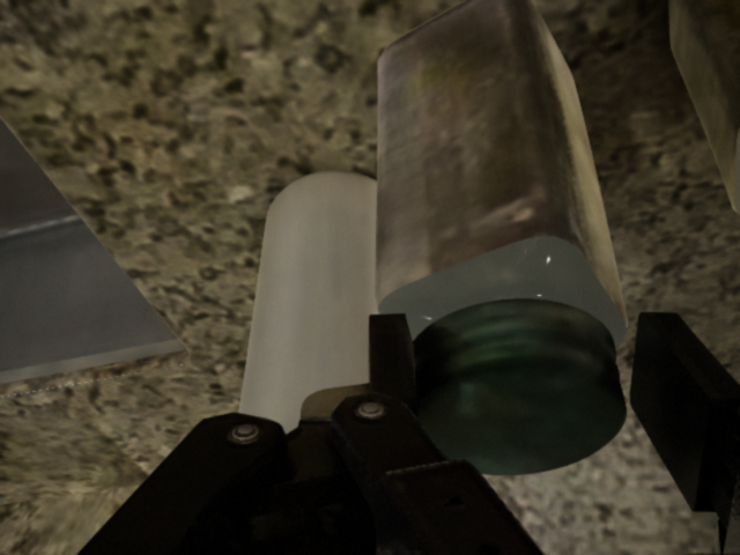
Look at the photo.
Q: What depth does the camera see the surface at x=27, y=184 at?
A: About 547 mm
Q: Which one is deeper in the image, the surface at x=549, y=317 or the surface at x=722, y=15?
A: The surface at x=722, y=15
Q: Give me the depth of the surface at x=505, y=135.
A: About 177 mm
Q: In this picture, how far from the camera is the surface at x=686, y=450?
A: About 139 mm
